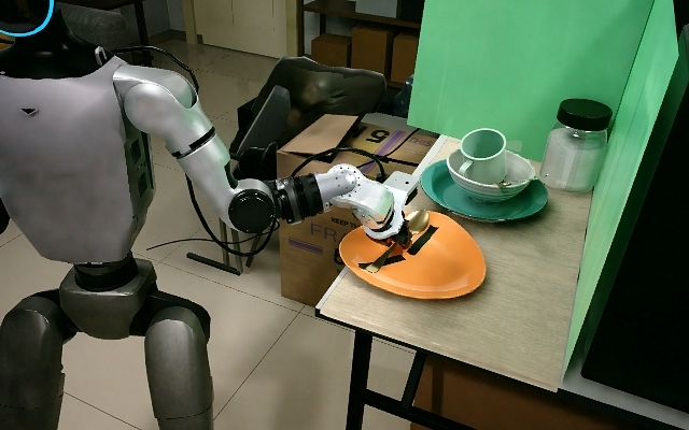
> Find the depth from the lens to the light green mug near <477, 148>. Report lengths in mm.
1160mm
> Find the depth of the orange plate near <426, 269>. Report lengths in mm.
945mm
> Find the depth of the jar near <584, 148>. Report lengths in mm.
1129mm
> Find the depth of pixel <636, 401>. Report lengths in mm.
740mm
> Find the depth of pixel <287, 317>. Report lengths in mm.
1917mm
